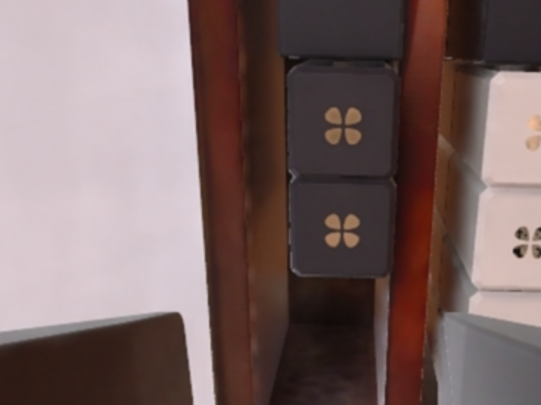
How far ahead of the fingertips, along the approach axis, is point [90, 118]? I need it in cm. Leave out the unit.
24.2
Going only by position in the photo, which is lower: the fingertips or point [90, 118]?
the fingertips
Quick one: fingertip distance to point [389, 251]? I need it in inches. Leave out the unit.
2.1
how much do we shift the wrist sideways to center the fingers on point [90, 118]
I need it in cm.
left 12.5
